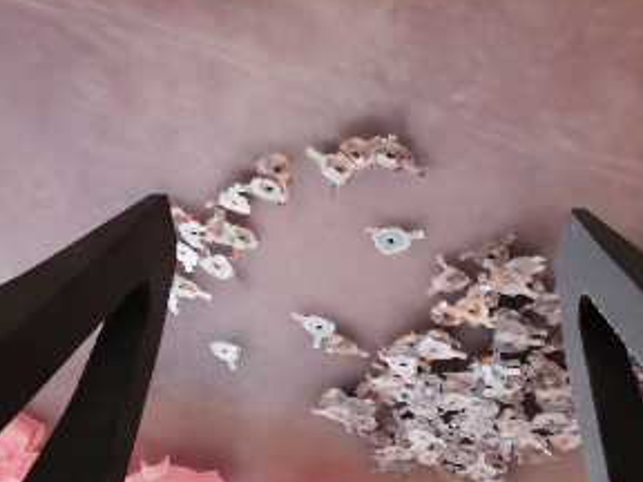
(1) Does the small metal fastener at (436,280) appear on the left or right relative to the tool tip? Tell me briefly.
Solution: Right.
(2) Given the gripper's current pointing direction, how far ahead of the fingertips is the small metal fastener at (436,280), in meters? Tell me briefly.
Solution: 0.039 m along the approach axis.
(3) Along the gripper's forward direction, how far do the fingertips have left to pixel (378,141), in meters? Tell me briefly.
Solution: 0.039 m.
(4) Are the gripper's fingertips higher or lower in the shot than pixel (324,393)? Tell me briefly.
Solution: The gripper's fingertips are higher in the shot.
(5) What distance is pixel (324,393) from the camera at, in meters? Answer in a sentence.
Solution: It's roughly 0.231 m from the lens.
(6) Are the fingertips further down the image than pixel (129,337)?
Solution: No.
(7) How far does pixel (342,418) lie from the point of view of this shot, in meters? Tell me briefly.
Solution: About 0.220 m from the camera.
